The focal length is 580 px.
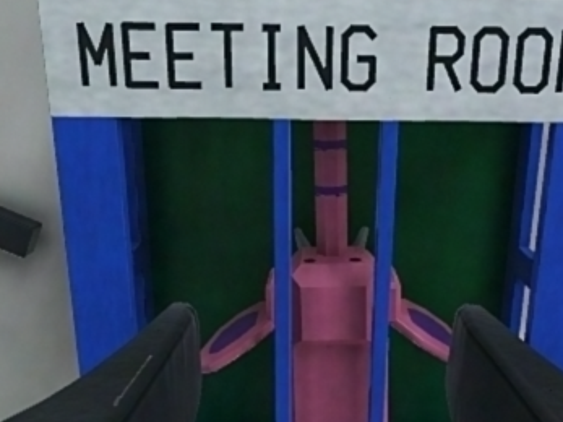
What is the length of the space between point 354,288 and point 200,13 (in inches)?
3.14

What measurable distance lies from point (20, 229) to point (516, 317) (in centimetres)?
18.1

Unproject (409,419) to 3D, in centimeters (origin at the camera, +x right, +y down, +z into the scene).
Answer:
(5.1, 8.2, 22.2)

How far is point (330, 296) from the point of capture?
16.0 cm

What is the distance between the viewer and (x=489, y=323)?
0.357 feet

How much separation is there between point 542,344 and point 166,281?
0.423 feet

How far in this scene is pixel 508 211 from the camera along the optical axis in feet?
0.66

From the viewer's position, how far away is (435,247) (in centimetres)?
20.5

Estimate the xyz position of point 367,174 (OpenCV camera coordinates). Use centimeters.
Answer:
(3.0, -1.2, 20.1)

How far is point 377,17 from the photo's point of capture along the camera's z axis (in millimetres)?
133

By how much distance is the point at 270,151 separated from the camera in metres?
0.20

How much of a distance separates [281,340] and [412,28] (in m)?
0.08

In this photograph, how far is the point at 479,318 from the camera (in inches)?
4.38

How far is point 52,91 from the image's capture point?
14.2 cm

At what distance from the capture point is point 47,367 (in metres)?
0.24

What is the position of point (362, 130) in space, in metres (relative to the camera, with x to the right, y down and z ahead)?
(0.028, -0.027, 0.197)
